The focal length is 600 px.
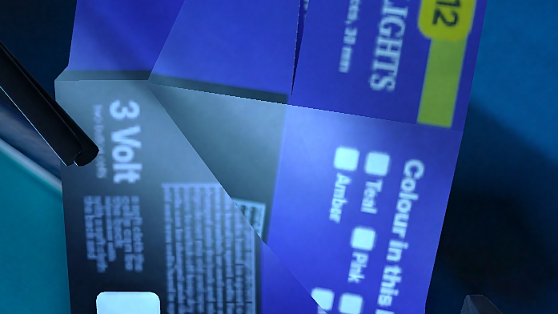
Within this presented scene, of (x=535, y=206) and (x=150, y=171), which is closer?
(x=150, y=171)

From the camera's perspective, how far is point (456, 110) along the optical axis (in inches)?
4.55

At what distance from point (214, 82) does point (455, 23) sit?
48 millimetres

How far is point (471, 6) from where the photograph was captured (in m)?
0.114

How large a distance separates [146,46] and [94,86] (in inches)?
0.52

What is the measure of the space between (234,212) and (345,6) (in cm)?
4.7

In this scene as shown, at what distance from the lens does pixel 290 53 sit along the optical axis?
4.61 inches

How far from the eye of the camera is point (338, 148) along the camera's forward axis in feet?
0.390

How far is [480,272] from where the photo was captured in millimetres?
913

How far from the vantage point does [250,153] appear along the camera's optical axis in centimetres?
12.1

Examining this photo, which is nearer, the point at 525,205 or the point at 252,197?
the point at 252,197

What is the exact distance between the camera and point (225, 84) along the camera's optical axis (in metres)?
0.119

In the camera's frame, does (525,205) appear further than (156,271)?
Yes

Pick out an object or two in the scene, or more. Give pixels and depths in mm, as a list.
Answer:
- flat purple box (367,62): 116 mm

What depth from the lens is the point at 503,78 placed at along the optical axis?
857mm

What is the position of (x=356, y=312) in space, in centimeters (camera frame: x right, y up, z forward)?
(1.6, -3.3, 12.6)

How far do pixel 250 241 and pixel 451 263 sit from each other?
0.846 meters

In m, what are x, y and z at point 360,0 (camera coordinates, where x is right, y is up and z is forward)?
(0.016, 0.030, 0.116)
